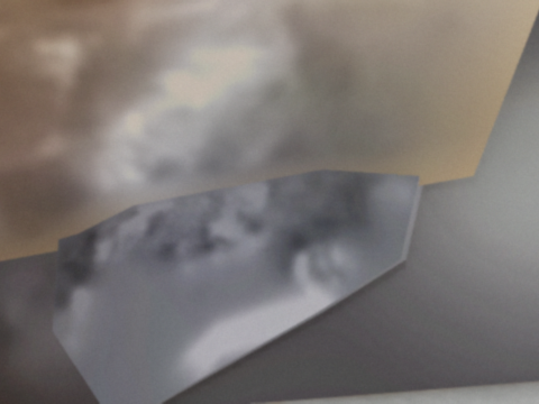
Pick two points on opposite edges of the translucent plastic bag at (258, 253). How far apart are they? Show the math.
Physical span ~ 31.4 cm
Endpoints: (60, 343), (418, 181)
Span in the image = sqrt((418 - 60)**2 + (343 - 181)**2) = 393 px
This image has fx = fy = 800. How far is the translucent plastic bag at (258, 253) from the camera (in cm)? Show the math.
Distance = focal length * physical span / span in the image = 800 * 31.4 / 393 = 63.9 cm
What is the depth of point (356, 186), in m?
0.64
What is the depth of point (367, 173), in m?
0.65
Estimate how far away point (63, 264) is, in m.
0.63
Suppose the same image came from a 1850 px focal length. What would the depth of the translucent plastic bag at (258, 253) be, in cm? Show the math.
Distance = focal length * physical span / span in the image = 1850 * 31.4 / 393 = 147.8 cm
